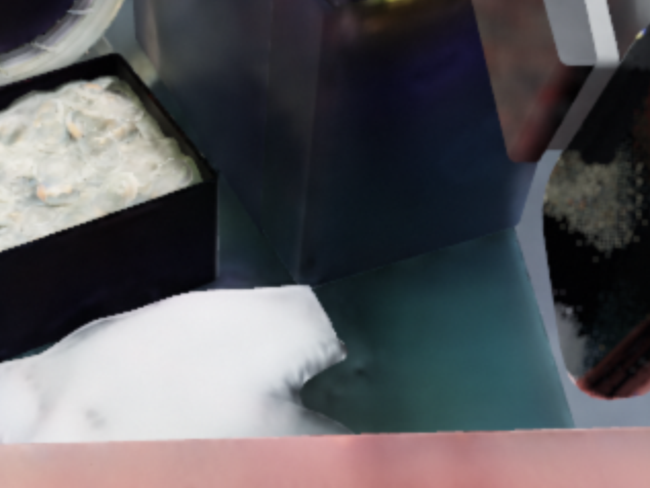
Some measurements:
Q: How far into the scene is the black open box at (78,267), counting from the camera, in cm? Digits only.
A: 38
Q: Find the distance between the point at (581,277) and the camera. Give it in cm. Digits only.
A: 13
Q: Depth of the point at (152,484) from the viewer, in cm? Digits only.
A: 24
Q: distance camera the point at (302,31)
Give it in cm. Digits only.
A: 36
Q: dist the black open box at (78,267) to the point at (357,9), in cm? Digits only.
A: 13
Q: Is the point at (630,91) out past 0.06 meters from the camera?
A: Yes
